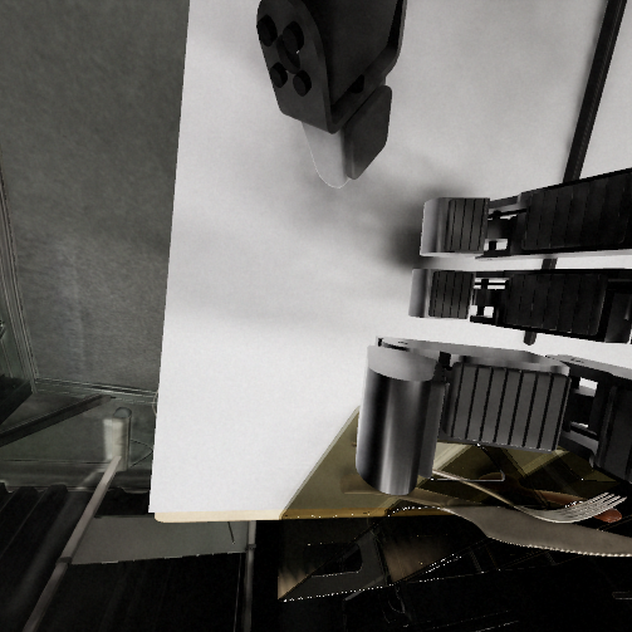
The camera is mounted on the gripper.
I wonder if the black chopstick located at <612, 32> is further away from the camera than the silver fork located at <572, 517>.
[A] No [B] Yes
A
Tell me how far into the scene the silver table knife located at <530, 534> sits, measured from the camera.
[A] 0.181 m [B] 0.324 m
A
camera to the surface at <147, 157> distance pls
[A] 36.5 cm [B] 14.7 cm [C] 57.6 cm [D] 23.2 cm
C
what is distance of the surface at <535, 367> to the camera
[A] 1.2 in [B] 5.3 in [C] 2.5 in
C
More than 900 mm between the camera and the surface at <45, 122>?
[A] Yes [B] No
B
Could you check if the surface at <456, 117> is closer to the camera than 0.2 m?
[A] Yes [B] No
A
